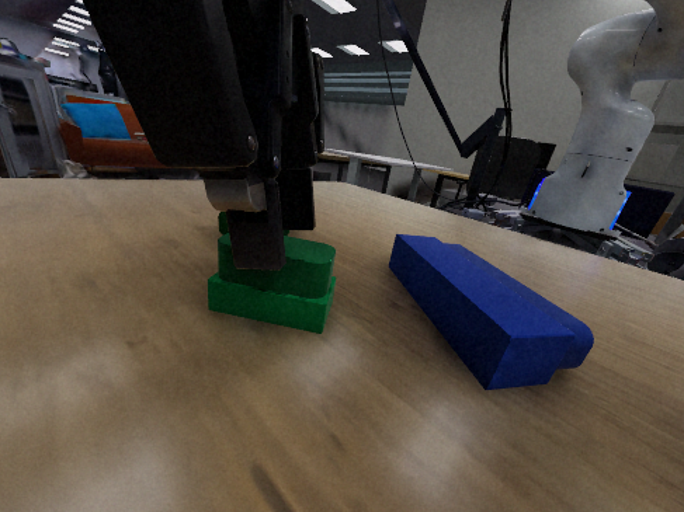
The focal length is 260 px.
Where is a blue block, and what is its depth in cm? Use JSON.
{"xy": [525, 344], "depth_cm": 11.5}
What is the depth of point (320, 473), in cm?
8.2
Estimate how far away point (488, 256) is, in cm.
31.4
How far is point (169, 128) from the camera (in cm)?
7.1
